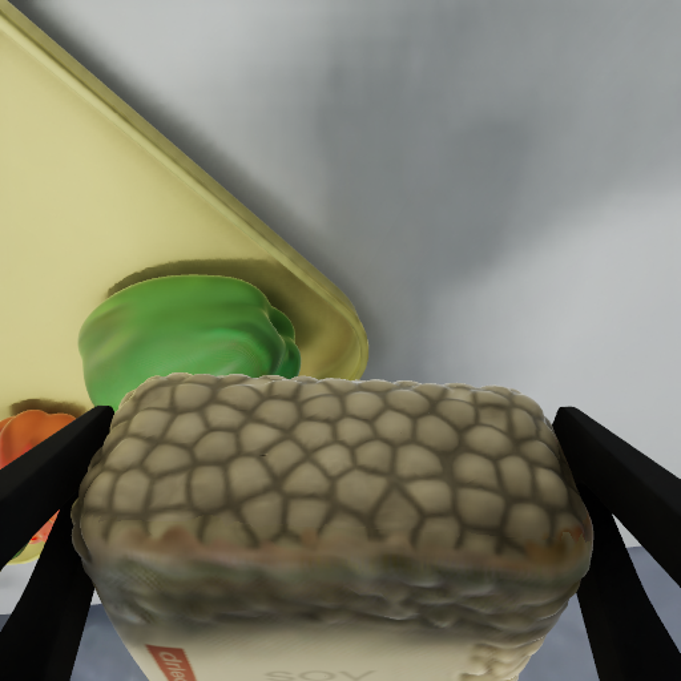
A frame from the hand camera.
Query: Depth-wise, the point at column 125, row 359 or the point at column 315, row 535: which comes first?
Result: the point at column 315, row 535
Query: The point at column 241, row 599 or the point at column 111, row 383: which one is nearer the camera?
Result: the point at column 241, row 599
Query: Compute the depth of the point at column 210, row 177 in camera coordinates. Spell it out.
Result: one hundred eighty-three millimetres
